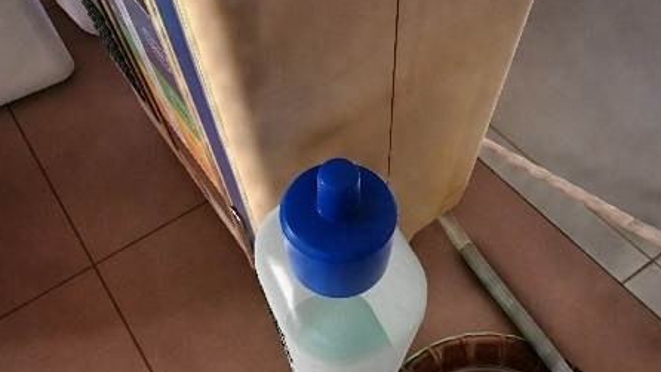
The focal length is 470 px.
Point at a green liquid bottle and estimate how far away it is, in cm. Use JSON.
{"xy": [384, 322], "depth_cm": 12.7}
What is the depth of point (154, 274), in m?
0.33
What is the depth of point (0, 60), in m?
0.37
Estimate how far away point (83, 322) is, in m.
0.31
